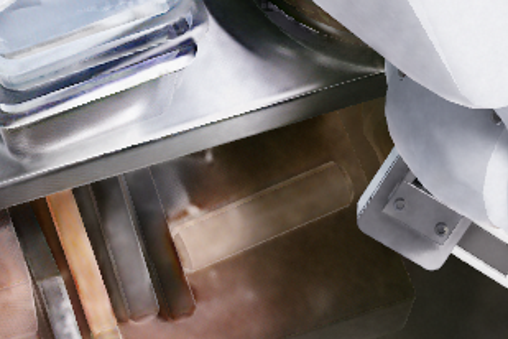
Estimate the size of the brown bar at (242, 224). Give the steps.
True span ≈ 18.0 cm
Endpoints: (177, 252), (350, 179)
Span in pixels = sqrt((350 - 177)^2 + (252 - 179)^2) = 188 px
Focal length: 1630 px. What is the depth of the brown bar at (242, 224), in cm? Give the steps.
Depth = focal length * true span / span in pixels = 1630 * 18.0 / 188 = 156.1 cm
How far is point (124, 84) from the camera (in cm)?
121.7
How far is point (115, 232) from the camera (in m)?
1.522
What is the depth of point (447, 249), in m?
0.685
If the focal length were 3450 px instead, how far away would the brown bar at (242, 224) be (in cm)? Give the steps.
Depth = focal length * true span / span in pixels = 3450 * 18.0 / 188 = 330.3 cm
